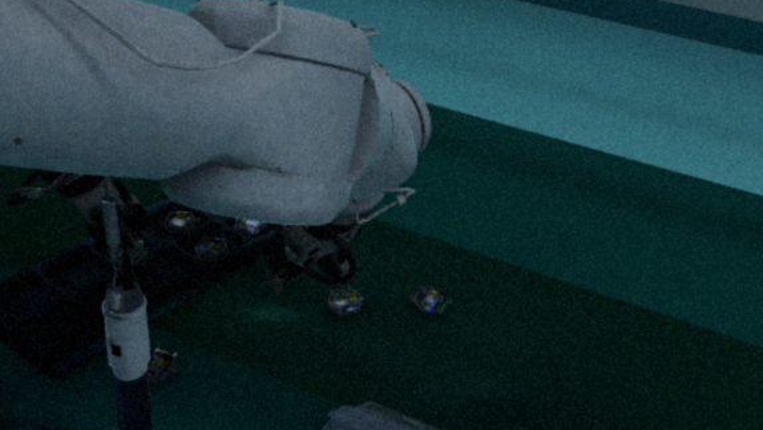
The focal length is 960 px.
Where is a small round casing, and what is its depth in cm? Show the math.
Position in the image: (340, 300)
Edges: (328, 303), (363, 298)
Span in the image = sqrt((363 - 328)**2 + (303 - 298)**2) = 35 px
Actual span ~ 4.0 cm
Distance from the camera = focal length * actual span / span in the image = 960 * 4.0 / 35 = 109.7 cm
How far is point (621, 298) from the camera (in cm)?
111.0
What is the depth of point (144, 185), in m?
1.257
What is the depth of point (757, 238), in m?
1.230
